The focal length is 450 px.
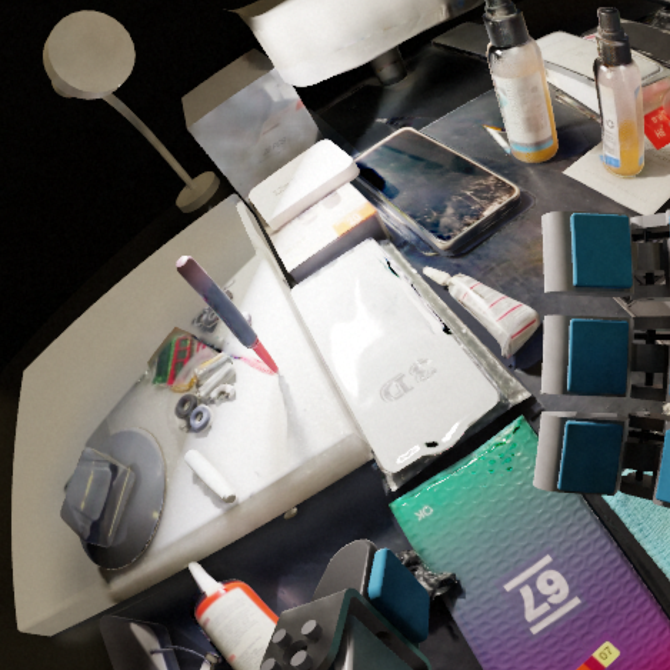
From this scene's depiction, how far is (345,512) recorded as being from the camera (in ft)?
0.819

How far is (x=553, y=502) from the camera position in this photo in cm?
19.0

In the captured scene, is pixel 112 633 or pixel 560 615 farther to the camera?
pixel 112 633

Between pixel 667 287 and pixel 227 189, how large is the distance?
0.509 metres

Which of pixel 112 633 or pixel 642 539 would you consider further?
pixel 112 633

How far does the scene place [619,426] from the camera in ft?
0.373

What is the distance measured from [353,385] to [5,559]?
1.587ft

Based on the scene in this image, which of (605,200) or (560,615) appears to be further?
(605,200)

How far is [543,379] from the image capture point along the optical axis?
0.129 m

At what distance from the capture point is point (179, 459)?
28.0cm

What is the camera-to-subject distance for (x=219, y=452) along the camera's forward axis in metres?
0.267

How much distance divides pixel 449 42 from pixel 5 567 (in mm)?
851

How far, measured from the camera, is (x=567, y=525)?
181mm

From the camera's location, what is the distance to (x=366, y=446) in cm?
24.8

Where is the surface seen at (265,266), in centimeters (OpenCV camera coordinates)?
(-5.4, -5.3, 34.2)

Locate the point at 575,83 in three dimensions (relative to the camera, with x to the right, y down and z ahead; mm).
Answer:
(215, -236, 329)

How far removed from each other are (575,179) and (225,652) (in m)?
0.397
